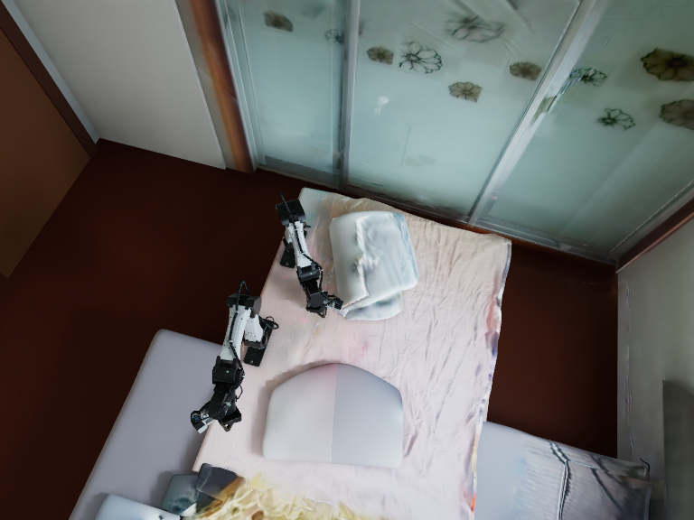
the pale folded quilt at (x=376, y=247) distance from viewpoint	1.99 meters
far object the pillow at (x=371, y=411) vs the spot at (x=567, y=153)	The spot at (x=567, y=153)
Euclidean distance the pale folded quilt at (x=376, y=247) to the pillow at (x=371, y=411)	0.67 meters
